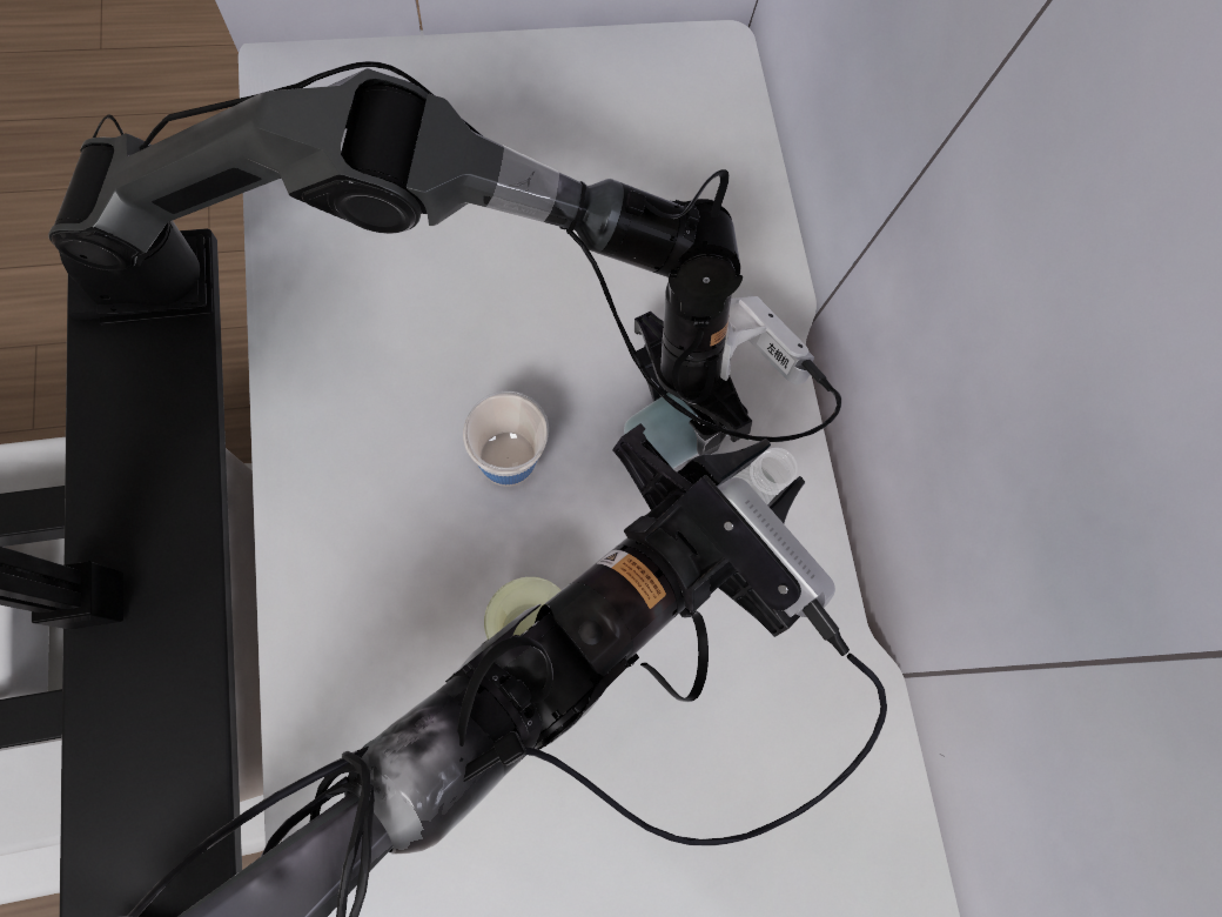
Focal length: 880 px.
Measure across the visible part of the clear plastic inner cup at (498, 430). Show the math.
Actual size ≈ 7.6 cm
Endpoints: (465, 430), (548, 430)
Size in pixels = 548 - 465 = 83 px
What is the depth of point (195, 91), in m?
1.807
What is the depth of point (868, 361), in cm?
88.4
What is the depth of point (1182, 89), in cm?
46.1
